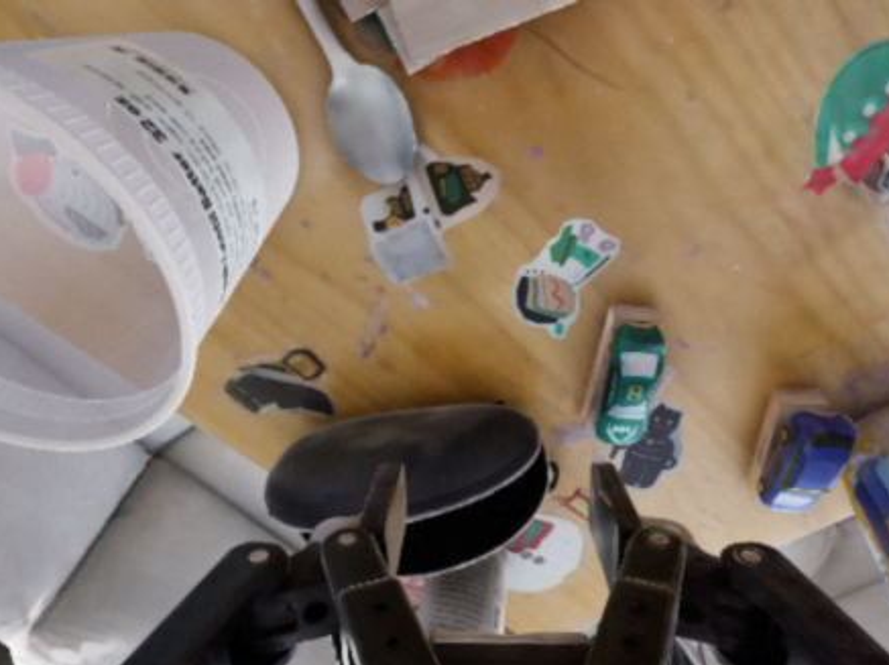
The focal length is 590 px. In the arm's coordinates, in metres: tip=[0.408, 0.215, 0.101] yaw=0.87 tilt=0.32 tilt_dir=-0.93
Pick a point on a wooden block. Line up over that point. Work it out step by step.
Wooden block: at (641, 316)
Where the gripper would land: (509, 277)
Error right in the picture ≈ 0.066 m
Error up in the picture ≈ -0.013 m
Picture right, in the arm's axes = (cos(yaw), sin(yaw)) = (cos(0.87), sin(0.87)) = (0.645, 0.764)
Picture up, in the arm's axes = (-sin(yaw), cos(yaw)) = (-0.764, 0.645)
Move = error right × picture right + error up × picture up = 0.066 × (0.645, 0.764) + (-0.013) × (-0.764, 0.645) = (0.053, 0.042) m
Goal = tip + move = (0.408, 0.215) + (0.053, 0.042) = (0.461, 0.257) m
Distance to move = √(0.053² + 0.042²) = 0.068 m
Already lined up (within 0.02 m)? 0.068 ≥ 0.02, so no
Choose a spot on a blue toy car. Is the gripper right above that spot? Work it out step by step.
Blue toy car: at (818, 462)
Where the gripper would land: (509, 277)
Error right in the picture ≈ 0.163 m
Error up in the picture ≈ -0.081 m
Picture right, in the arm's axes = (cos(yaw), sin(yaw)) = (cos(0.87), sin(0.87)) = (0.645, 0.764)
Picture up, in the arm's axes = (-sin(yaw), cos(yaw)) = (-0.764, 0.645)
Move = error right × picture right + error up × picture up = 0.163 × (0.645, 0.764) + (-0.081) × (-0.764, 0.645) = (0.167, 0.072) m
Goal = tip + move = (0.408, 0.215) + (0.167, 0.072) = (0.575, 0.287) m
Distance to move = √(0.167² + 0.072²) = 0.182 m
Lined up (within 0.02 m)? 0.182 ≥ 0.02, so no
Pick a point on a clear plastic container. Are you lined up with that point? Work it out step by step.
Clear plastic container: at (68, 243)
Where the gripper would land: (509, 277)
Error right in the picture ≈ -0.176 m
Error up in the picture ≈ 0.039 m
Picture right, in the arm's axes = (cos(yaw), sin(yaw)) = (cos(0.87), sin(0.87)) = (0.645, 0.764)
Picture up, in the arm's axes = (-sin(yaw), cos(yaw)) = (-0.764, 0.645)
Move = error right × picture right + error up × picture up = -0.176 × (0.645, 0.764) + 0.039 × (-0.764, 0.645) = (-0.143, -0.109) m
Goal = tip + move = (0.408, 0.215) + (-0.143, -0.109) = (0.265, 0.106) m
Distance to move = √((-0.143)² + (-0.109)²) = 0.180 m
Lined up (within 0.02 m)? 0.180 ≥ 0.02, so no
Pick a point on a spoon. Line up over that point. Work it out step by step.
Spoon: at (367, 129)
Where the gripper would land: (509, 277)
Error right in the picture ≈ -0.062 m
Error up in the picture ≈ 0.072 m
Picture right, in the arm's axes = (cos(yaw), sin(yaw)) = (cos(0.87), sin(0.87)) = (0.645, 0.764)
Picture up, in the arm's axes = (-sin(yaw), cos(yaw)) = (-0.764, 0.645)
Move = error right × picture right + error up × picture up = -0.062 × (0.645, 0.764) + 0.072 × (-0.764, 0.645) = (-0.095, -0.001) m
Goal = tip + move = (0.408, 0.215) + (-0.095, -0.001) = (0.313, 0.214) m
Distance to move = √((-0.095)² + (-0.001)²) = 0.095 m
Already lined up (within 0.02 m)? 0.095 ≥ 0.02, so no
